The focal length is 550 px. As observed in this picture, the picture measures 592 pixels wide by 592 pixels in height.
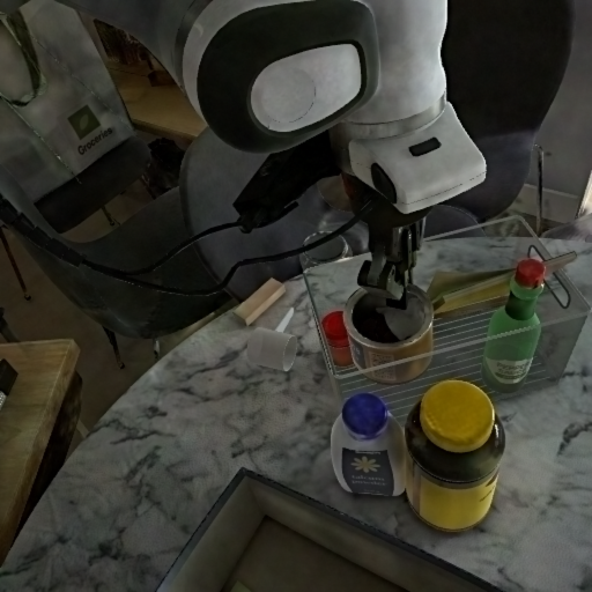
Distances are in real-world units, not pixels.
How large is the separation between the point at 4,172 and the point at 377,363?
3.115 feet

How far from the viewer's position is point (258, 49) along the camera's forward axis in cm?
28.9

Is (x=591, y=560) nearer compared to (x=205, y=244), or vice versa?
(x=591, y=560)

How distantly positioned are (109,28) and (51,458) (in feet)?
5.66

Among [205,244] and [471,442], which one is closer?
[471,442]

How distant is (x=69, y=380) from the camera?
798 mm

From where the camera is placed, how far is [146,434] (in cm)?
64.3

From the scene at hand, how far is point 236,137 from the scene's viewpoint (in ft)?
1.07

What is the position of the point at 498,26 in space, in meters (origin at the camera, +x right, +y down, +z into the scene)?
(0.505, -0.671, 1.356)

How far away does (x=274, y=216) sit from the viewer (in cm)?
42.0

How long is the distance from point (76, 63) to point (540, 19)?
3.863 feet

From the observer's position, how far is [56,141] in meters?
1.48

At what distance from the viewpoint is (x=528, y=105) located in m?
1.41

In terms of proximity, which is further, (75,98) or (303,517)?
(75,98)

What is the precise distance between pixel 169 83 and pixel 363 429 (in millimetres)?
1725

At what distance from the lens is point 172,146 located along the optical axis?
216.6 cm

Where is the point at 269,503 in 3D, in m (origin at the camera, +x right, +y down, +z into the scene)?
(-0.024, 0.194, 0.510)
